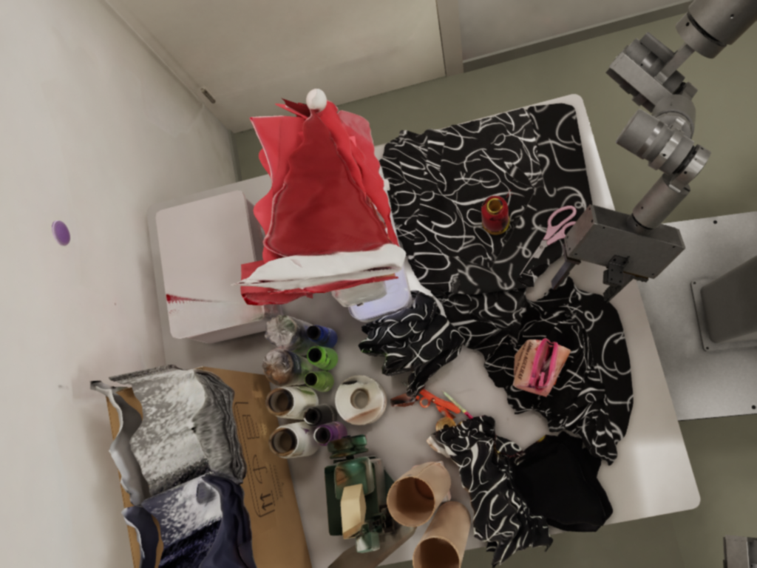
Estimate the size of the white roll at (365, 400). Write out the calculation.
Physical size ≈ 10.7 cm
Opposite edges: (335, 400), (386, 400)
Apparent size = 386 − 335 = 51 px
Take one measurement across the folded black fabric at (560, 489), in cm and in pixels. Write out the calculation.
Physical size ≈ 16.9 cm
Opposite edges: (534, 516), (595, 457)
Apparent size = √((595 − 534)² + (516 − 457)²) = 85 px
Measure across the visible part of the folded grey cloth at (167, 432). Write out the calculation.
Physical size ≈ 20.8 cm
Opposite edges: (110, 445), (234, 417)
Apparent size = √((234 − 110)² + (445 − 417)²) = 127 px
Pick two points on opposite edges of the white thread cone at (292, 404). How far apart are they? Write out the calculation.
Physical size ≈ 6.3 cm
Opposite edges: (292, 386), (292, 418)
Apparent size = 418 − 386 = 32 px
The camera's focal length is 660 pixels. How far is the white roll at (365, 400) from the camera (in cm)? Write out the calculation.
Depth = focal length × physical size ÷ apparent size = 660 × 10.7 ÷ 51 = 138.5 cm
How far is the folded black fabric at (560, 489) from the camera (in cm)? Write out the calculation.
Depth = focal length × physical size ÷ apparent size = 660 × 16.9 ÷ 85 = 131.2 cm
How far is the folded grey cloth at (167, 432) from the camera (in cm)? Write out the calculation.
Depth = focal length × physical size ÷ apparent size = 660 × 20.8 ÷ 127 = 108.1 cm
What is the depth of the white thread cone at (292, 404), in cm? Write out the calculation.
Depth = focal length × physical size ÷ apparent size = 660 × 6.3 ÷ 32 = 129.9 cm
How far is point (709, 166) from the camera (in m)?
2.163
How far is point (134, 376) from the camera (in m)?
1.092
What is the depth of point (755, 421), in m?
1.997
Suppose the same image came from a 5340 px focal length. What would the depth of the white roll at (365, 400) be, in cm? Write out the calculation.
Depth = focal length × physical size ÷ apparent size = 5340 × 10.7 ÷ 51 = 1120.4 cm
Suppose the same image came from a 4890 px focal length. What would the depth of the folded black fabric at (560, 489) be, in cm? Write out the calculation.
Depth = focal length × physical size ÷ apparent size = 4890 × 16.9 ÷ 85 = 972.2 cm
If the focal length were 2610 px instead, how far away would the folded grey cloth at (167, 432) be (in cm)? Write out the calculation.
Depth = focal length × physical size ÷ apparent size = 2610 × 20.8 ÷ 127 = 427.5 cm
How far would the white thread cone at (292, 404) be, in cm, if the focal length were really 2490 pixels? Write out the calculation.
Depth = focal length × physical size ÷ apparent size = 2490 × 6.3 ÷ 32 = 490.2 cm
